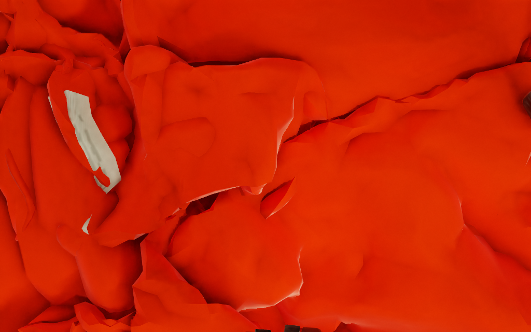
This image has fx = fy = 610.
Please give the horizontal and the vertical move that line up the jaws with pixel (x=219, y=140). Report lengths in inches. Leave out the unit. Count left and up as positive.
[0, 1]
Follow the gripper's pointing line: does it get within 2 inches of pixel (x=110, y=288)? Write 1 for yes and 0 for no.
1
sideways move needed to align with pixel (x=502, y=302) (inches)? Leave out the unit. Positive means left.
-2
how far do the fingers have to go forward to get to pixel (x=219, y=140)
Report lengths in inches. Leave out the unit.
1
